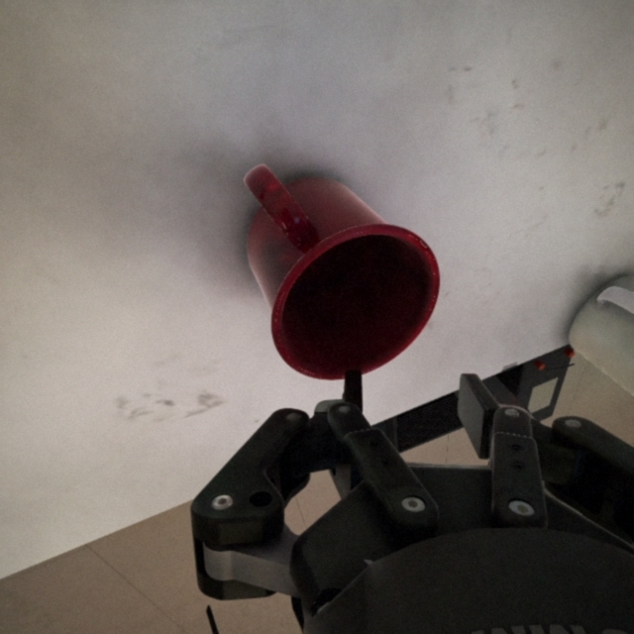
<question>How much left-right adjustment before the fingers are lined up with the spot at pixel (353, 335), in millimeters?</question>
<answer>The left-right offset of the spot at pixel (353, 335) with respect to the end effector is 26 millimeters to the left.</answer>
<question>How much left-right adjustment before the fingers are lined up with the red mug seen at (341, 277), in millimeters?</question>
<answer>The left-right offset of the red mug seen at (341, 277) with respect to the end effector is 35 millimeters to the left.</answer>
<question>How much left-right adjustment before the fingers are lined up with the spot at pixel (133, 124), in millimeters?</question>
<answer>The left-right offset of the spot at pixel (133, 124) with respect to the end effector is 144 millimeters to the left.</answer>
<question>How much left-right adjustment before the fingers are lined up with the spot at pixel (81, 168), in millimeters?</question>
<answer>The left-right offset of the spot at pixel (81, 168) with respect to the end effector is 172 millimeters to the left.</answer>
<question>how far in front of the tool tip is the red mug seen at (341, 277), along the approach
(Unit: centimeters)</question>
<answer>The red mug seen at (341, 277) lies ahead of the gripper tips, along the gripper axis, by 13.2 centimeters.</answer>
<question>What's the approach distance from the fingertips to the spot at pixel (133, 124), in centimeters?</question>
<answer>Along where the gripper points, the separation between its tips and the spot at pixel (133, 124) is 4.7 centimeters.</answer>
